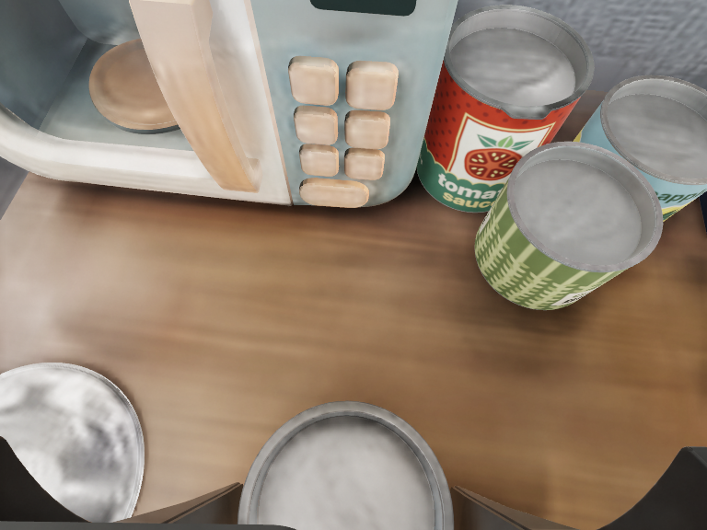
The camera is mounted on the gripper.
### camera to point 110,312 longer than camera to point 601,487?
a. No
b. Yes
b. Yes

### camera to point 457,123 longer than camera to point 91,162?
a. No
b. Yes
a. No

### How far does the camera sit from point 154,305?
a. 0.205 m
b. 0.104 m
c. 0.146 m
a. 0.205 m

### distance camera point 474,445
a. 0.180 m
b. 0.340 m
a. 0.180 m

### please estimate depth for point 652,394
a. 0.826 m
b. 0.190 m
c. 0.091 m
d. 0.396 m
b. 0.190 m

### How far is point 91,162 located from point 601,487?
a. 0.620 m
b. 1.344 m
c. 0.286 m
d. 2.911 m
c. 0.286 m

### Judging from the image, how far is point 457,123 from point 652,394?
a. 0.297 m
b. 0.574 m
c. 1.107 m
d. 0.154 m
d. 0.154 m

